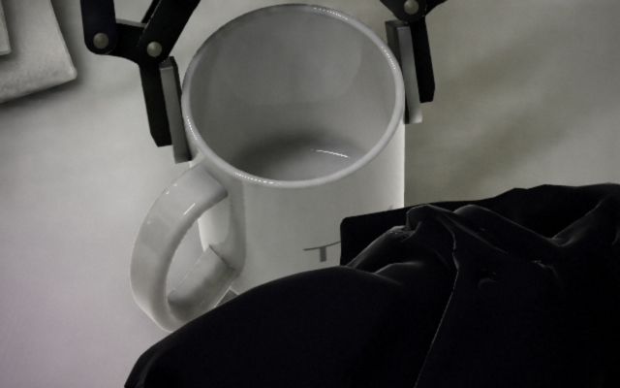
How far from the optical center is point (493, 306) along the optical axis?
476mm

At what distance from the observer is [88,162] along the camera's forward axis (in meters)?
0.920

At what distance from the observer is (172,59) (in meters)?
0.811

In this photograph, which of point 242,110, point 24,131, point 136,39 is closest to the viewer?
point 136,39

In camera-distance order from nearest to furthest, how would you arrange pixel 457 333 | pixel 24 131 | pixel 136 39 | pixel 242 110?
pixel 457 333 → pixel 136 39 → pixel 242 110 → pixel 24 131

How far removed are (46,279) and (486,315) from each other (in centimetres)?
43.8

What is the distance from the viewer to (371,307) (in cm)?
48.2

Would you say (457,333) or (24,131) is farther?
(24,131)

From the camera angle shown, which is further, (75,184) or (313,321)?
(75,184)

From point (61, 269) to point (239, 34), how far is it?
13.6 centimetres

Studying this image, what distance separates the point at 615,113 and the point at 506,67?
0.169 feet

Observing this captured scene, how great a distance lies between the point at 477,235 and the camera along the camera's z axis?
1.610 feet

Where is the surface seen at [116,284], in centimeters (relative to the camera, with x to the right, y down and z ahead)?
(-7.8, 3.7, 88.7)

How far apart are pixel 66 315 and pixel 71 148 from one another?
81 mm

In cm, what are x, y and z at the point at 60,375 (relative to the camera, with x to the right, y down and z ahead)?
(-9.8, 7.2, 86.5)

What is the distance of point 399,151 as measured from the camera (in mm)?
810

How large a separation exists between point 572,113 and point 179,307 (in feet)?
0.636

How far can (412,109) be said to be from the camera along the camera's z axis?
813mm

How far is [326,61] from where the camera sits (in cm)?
84.5

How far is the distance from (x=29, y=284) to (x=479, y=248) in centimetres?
43.1

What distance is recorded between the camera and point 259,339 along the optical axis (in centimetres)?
48.2

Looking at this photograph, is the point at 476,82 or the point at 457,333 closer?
the point at 457,333

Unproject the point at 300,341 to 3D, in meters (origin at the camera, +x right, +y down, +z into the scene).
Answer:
(-0.002, 0.032, 0.480)
